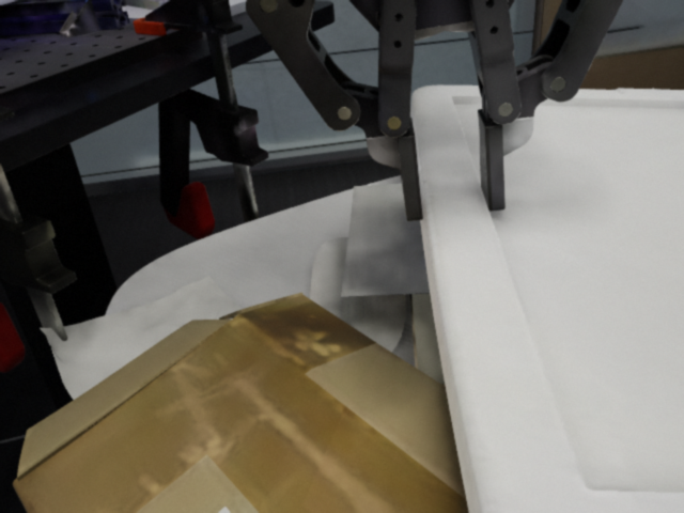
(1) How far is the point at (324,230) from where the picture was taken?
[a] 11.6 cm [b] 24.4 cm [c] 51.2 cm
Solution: c
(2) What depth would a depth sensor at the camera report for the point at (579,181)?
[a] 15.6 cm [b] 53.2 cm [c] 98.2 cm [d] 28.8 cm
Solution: d
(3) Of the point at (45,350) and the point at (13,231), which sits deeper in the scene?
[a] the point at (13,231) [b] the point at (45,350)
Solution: b
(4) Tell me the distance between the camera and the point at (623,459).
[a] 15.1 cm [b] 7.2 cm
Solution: a
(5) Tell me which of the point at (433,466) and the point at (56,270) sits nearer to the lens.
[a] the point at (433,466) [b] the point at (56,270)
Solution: a
